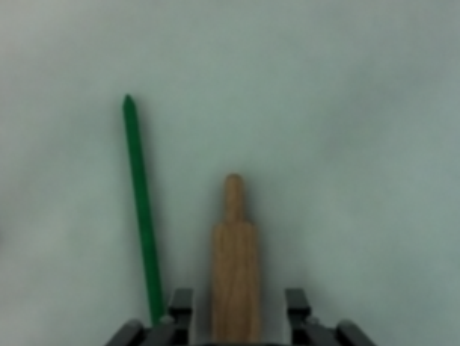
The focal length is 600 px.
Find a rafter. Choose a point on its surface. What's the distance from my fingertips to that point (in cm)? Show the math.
Where the fingertips would meet: pixel (239, 314), depth: about 20.8 cm
Rafter: pixel (231, 292), depth: about 22.2 cm
Ahead = object depth - fingertip depth = 22.2 - 20.8 = 1.4 cm
Right of the fingertips: about -0.3 cm
Down from the fingertips: about -0.6 cm
Straight-line distance = sqrt(ahead^2 + right^2 + down^2) = sqrt(1.4^2 + (-0.3)^2 + (-0.6)^2) = 1.6 cm
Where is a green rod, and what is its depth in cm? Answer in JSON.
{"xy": [141, 209], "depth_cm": 23.9}
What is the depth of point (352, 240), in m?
0.242
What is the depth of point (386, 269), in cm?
23.8
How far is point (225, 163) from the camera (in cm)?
25.3
